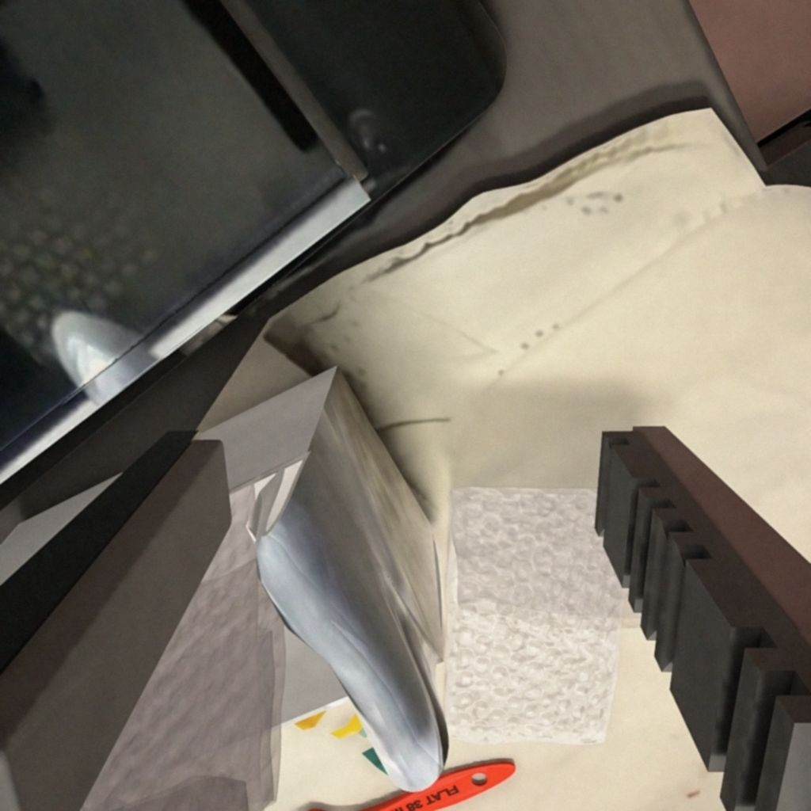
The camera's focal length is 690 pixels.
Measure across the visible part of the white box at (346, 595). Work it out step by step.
Real size ≈ 16.1 cm
Opposite edges: (289, 388), (401, 789)
Size in the image = √((401 − 289)² + (789 − 388)²) = 416 px
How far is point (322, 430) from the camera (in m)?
0.26
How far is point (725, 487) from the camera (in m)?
0.06
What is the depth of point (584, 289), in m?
0.30
